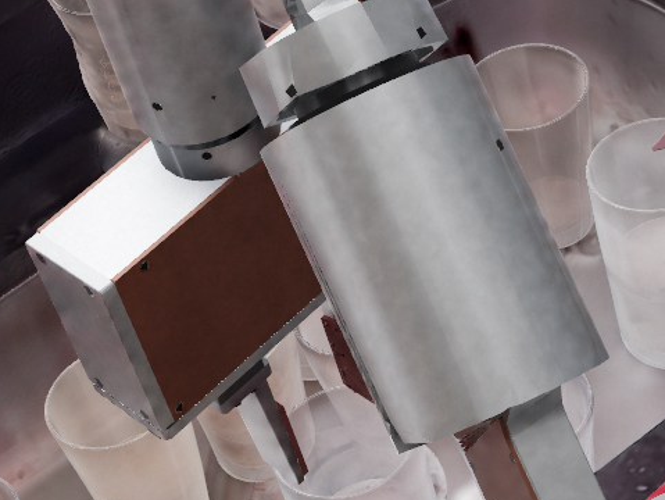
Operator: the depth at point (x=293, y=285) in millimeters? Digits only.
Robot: 851
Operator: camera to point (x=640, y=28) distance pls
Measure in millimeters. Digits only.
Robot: 1303
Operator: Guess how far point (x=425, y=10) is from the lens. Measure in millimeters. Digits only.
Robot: 711
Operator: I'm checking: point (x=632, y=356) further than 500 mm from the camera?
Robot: yes
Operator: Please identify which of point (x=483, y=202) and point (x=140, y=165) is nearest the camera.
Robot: point (x=483, y=202)
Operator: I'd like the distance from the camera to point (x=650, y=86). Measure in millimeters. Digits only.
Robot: 1325
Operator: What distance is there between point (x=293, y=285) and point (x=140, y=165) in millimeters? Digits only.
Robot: 76
